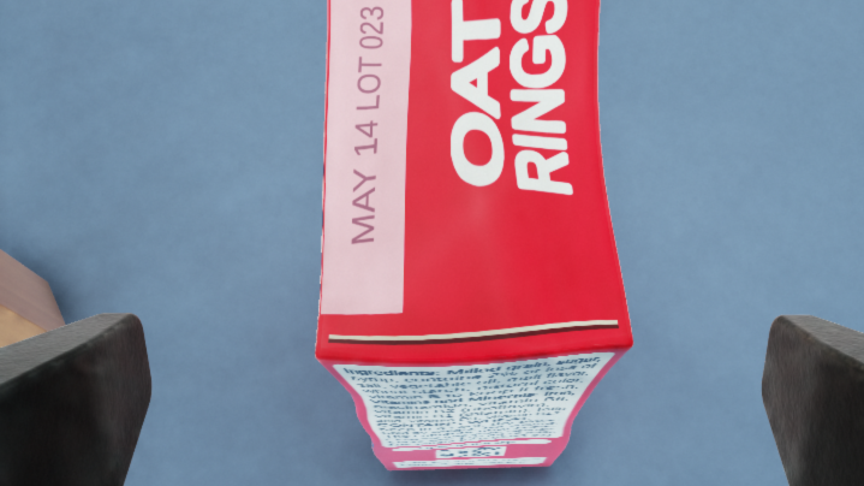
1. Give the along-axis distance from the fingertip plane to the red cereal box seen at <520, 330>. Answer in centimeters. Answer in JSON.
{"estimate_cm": 0.6}
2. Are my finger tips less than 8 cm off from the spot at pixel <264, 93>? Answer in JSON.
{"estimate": false}
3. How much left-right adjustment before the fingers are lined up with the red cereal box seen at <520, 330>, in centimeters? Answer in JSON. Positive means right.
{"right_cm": 0.8}
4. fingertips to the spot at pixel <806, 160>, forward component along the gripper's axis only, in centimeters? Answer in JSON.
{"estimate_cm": 15.5}
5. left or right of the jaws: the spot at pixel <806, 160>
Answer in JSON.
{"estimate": "right"}
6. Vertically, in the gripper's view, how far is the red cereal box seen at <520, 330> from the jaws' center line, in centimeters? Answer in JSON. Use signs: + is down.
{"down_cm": -0.2}
